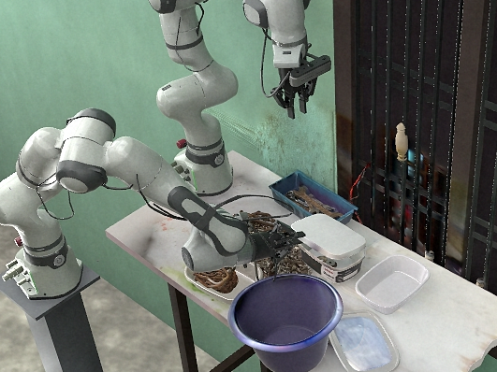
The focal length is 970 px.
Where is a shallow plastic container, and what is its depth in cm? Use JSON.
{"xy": [358, 335], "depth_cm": 261.2}
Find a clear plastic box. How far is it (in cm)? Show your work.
Position in the image: (392, 294)
Opposite edges: (375, 265), (410, 299)
Size in pixels = sqrt((410 - 375)^2 + (299 - 265)^2) = 49 px
Real size: about 14.4 cm
Depth = focal length * real size / size in pixels = 970 * 14.4 / 49 = 285.1 cm
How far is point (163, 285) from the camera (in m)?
4.23
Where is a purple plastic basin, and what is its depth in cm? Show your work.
Position in the image: (300, 336)
Opposite edges: (235, 297), (328, 339)
Size in pixels = sqrt((328 - 235)^2 + (339 - 297)^2) = 102 px
Real size: about 27.3 cm
Depth = focal length * real size / size in pixels = 970 * 27.3 / 102 = 259.6 cm
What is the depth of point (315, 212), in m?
2.99
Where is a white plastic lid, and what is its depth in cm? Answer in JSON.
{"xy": [326, 243], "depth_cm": 269.5}
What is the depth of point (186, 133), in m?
2.96
